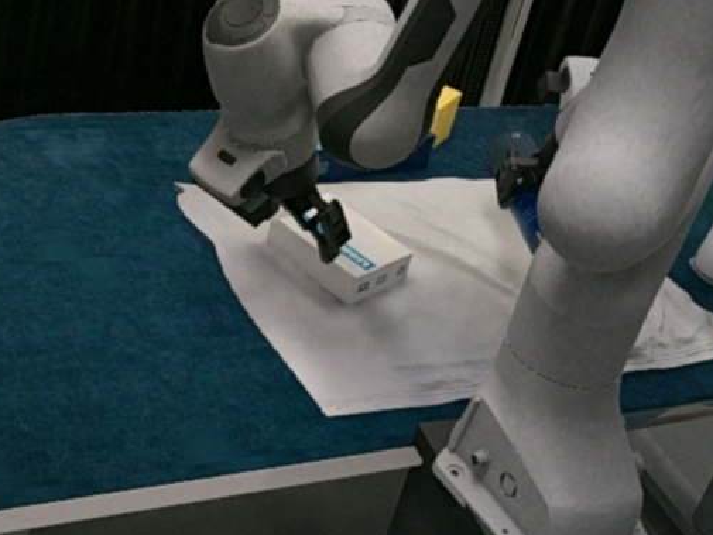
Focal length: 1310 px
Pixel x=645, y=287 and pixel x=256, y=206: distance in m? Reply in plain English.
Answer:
The segment joining pixel x=645, y=287 and pixel x=256, y=206 has a length of 0.37 m.
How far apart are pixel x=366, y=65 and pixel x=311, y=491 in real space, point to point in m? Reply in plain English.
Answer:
The segment joining pixel x=366, y=65 and pixel x=311, y=491 has a length of 1.25 m.
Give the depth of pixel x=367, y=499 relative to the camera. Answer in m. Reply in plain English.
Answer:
The estimated depth of pixel x=367, y=499 from the camera is 2.25 m.
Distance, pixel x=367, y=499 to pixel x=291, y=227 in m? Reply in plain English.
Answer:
The direct distance between pixel x=367, y=499 and pixel x=291, y=227 works out to 0.91 m.
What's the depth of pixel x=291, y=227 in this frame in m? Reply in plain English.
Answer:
From the lens, pixel x=291, y=227 is about 1.46 m away.
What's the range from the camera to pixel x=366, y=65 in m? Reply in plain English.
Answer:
Relative to the camera, pixel x=366, y=65 sits at a depth of 1.12 m.
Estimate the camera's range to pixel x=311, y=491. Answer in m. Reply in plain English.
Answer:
From the viewpoint of this photo, pixel x=311, y=491 is 2.23 m away.
